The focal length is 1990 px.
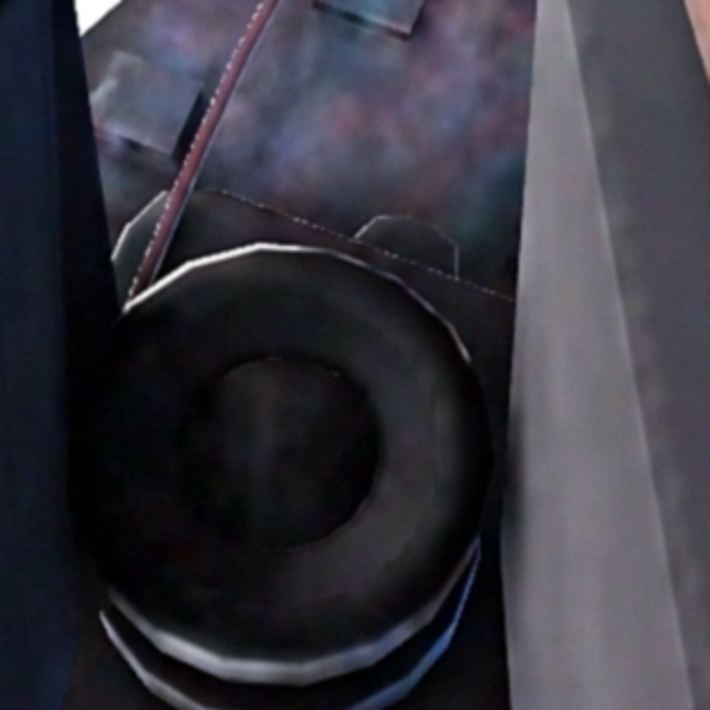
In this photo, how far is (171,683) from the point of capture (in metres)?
0.073

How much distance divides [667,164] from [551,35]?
0.042 ft

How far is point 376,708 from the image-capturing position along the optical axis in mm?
77

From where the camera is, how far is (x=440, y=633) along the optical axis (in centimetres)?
7.4

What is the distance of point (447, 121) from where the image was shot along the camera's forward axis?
0.306 feet

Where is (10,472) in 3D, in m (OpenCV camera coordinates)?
(-0.009, 0.003, 0.052)

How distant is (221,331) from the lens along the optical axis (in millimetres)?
65

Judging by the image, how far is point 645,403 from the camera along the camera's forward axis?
0.117 feet

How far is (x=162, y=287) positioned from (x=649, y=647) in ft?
0.112

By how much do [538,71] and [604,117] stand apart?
0.048ft

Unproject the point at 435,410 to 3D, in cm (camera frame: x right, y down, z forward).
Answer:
(0.3, 0.2, 6.4)

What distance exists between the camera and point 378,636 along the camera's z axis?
0.205ft

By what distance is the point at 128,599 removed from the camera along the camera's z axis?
0.206 ft

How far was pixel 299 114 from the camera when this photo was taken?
3.67 inches

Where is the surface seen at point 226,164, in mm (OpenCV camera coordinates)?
(-6, -9, 92)
